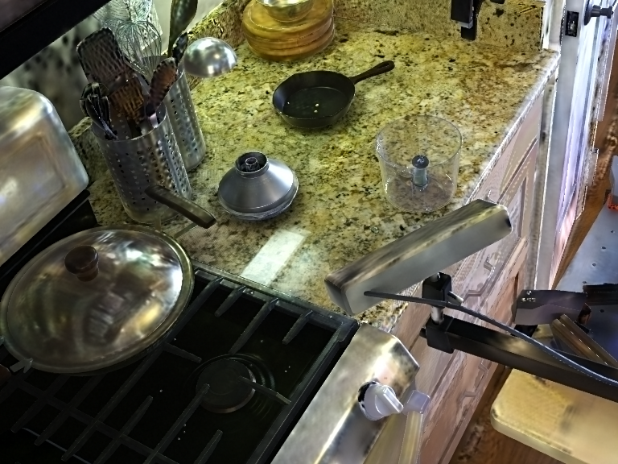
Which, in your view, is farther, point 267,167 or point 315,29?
point 315,29

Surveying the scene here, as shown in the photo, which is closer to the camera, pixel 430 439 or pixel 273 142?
pixel 273 142

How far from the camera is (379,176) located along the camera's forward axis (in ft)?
4.389

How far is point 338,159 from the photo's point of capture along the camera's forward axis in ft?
4.542

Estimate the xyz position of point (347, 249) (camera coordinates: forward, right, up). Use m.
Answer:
(1.224, 0.060, -0.027)

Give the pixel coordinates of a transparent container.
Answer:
(418, 188)

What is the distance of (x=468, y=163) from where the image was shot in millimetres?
1329

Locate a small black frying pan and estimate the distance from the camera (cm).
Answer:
(312, 109), 149.3 cm

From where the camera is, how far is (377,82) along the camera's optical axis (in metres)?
1.536

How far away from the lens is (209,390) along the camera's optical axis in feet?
3.502

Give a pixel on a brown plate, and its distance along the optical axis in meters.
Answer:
(299, 49), 1.601 meters

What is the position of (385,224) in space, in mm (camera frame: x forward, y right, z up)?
(1252, 123, 12)

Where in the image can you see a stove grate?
(260, 455)

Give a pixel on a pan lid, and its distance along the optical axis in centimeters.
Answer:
(84,304), 103.1 centimeters

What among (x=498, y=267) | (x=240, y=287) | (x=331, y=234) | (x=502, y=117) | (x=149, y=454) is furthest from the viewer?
(x=498, y=267)

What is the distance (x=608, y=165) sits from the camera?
260.7 cm

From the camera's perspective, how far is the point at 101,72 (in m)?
1.219

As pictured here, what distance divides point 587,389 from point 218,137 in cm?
94.1

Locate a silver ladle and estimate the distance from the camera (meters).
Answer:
[195,61], 1.247 meters

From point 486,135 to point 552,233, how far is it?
0.751 metres

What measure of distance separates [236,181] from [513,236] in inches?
29.46

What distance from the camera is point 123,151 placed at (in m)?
1.212

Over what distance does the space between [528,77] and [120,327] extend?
2.988 ft
